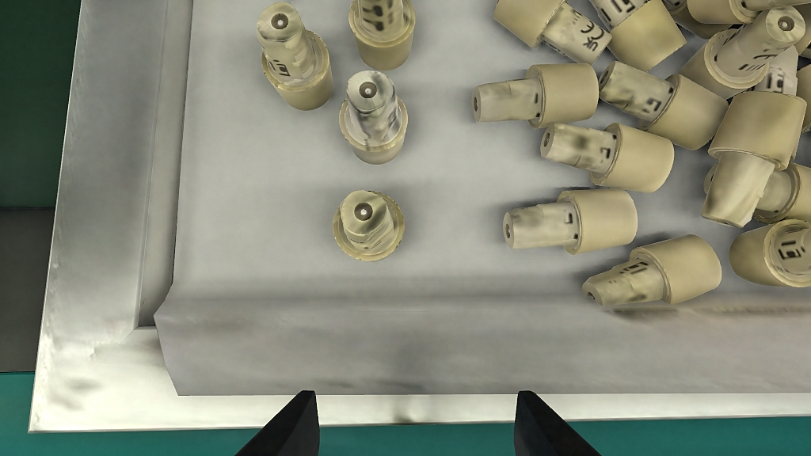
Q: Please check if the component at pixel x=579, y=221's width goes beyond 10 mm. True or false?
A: True
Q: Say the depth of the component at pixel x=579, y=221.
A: Close to 151 mm.
